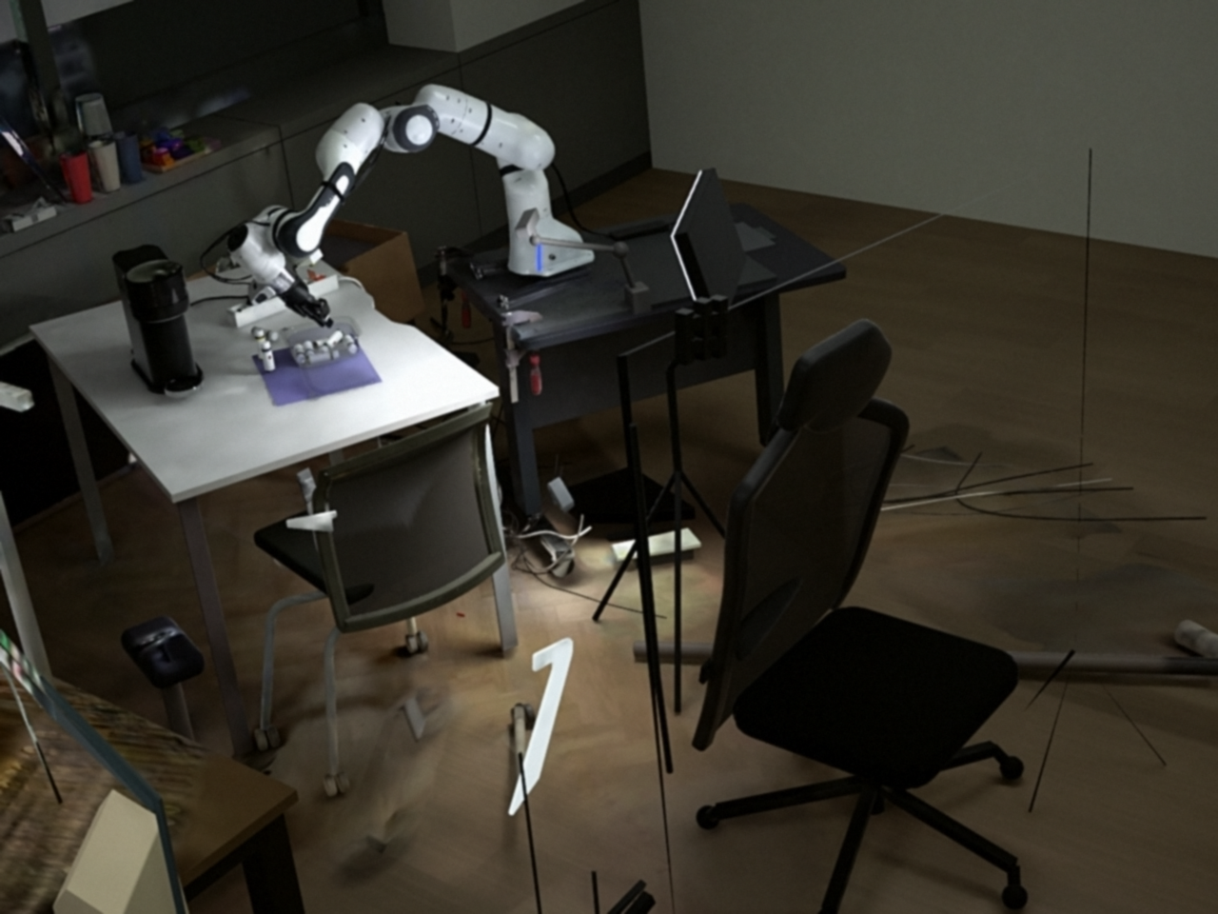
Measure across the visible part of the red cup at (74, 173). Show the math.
Physical size ~ 16.0 cm
Edge pixels: (71, 150), (79, 202)
Size in pixels = sqrt((79 - 71)**2 + (202 - 150)**2) = 53 px
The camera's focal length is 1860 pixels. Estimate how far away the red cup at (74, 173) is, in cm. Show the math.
Depth = focal length * physical size / size in pixels = 1860 * 16.0 / 53 = 561.5 cm
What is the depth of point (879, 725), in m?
3.618
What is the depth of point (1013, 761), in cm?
404.5
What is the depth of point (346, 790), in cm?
424.3
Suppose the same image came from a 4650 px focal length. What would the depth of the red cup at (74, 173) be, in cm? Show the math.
Depth = focal length * physical size / size in pixels = 4650 * 16.0 / 53 = 1403.8 cm
